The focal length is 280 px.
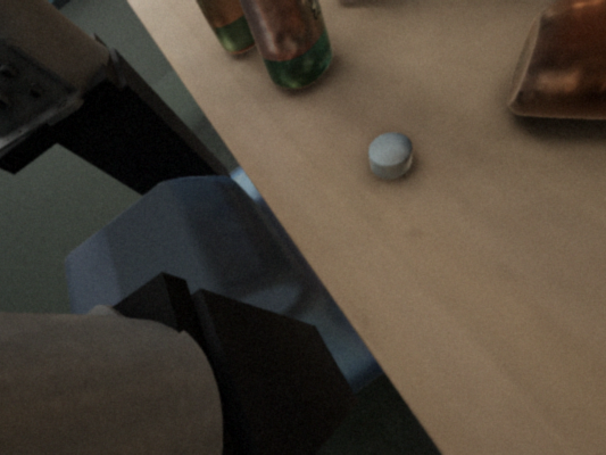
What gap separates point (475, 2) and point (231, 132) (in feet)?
0.826

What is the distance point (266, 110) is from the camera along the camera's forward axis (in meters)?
0.277

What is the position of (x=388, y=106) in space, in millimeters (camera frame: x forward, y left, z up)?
(233, -71, 102)

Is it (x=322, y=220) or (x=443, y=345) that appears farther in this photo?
(x=322, y=220)

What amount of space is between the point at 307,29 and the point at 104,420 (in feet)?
0.924

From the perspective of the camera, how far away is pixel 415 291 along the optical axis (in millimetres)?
170

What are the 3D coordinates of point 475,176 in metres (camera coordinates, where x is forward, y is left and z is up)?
(0.187, -0.115, 0.034)

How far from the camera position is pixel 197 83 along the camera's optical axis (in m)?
0.337

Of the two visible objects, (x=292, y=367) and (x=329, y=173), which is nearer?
(x=329, y=173)

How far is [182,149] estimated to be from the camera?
0.517m

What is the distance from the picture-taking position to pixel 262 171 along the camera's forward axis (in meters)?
0.247

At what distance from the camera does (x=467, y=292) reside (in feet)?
0.529

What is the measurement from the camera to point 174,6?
0.451 m

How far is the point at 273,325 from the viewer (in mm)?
318

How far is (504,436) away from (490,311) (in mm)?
58

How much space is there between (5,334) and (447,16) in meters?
0.378

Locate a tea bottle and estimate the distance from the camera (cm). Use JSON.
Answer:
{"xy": [290, 41], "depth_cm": 22.8}

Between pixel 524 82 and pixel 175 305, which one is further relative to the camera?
pixel 175 305
